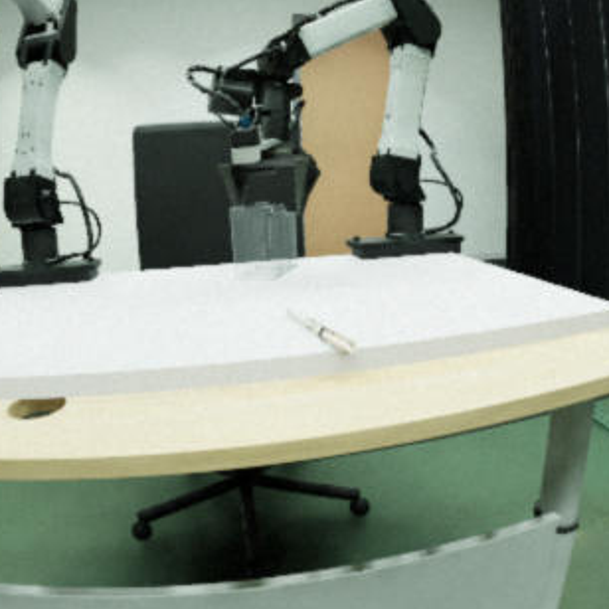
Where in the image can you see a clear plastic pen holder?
(271, 236)

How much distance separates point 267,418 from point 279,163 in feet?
1.569

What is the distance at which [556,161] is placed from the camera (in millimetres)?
1969

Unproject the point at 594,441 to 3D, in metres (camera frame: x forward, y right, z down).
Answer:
(1.343, 0.844, 0.431)

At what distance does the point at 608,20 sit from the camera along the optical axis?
57.73 inches

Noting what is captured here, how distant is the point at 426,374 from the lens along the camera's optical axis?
0.401 m

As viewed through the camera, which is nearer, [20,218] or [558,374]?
[558,374]

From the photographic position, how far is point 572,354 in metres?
0.404

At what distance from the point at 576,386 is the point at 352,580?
12.01 inches

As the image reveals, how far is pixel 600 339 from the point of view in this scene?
43.2cm

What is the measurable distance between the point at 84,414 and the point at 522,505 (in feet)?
3.633

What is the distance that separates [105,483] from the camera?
133.2cm

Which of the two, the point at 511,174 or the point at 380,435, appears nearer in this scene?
the point at 380,435

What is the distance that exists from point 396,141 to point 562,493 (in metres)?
0.584

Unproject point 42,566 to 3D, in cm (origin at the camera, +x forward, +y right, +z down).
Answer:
(97.7, -59.8, 59.6)

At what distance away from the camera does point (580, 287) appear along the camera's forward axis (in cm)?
192.2

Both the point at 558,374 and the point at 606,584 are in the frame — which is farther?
the point at 606,584

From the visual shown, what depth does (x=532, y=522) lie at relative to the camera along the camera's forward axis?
0.518m
